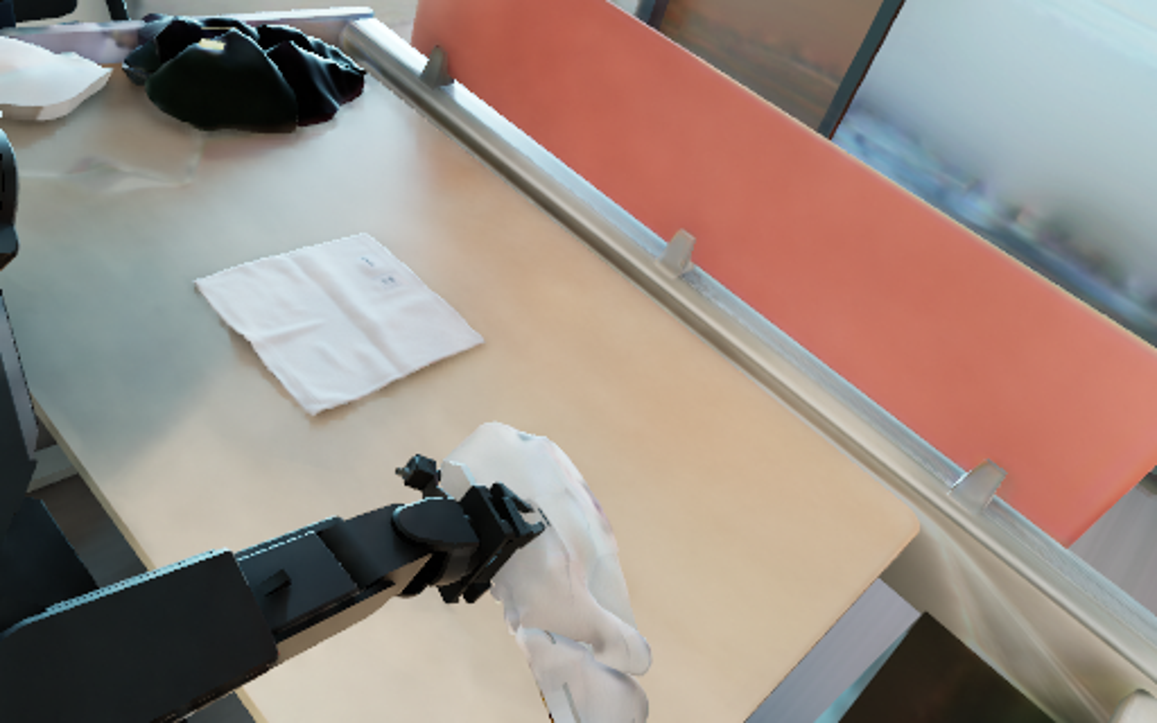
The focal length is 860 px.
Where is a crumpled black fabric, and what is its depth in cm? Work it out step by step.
Location: (245, 102)
Opposite edges: (144, 81), (286, 81)
Size in pixels = 286 - 144 = 142 px
Actual size ≈ 23.5 cm
Depth = focal length · actual size / size in pixels = 860 · 23.5 / 142 = 142.3 cm
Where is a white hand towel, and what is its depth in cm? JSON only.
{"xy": [344, 297], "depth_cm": 127.8}
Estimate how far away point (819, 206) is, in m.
1.309
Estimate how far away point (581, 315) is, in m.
1.432
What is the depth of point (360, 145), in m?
1.621
